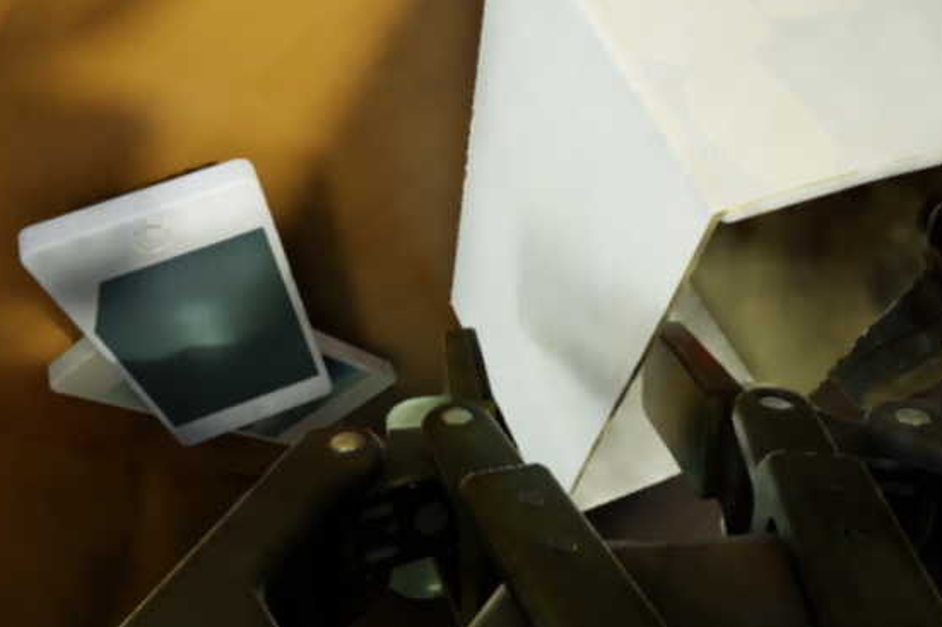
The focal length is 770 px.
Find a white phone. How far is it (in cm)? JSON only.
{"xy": [147, 263], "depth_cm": 17.4}
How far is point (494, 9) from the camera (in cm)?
16.5
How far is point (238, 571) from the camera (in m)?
0.091
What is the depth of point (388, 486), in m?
0.116
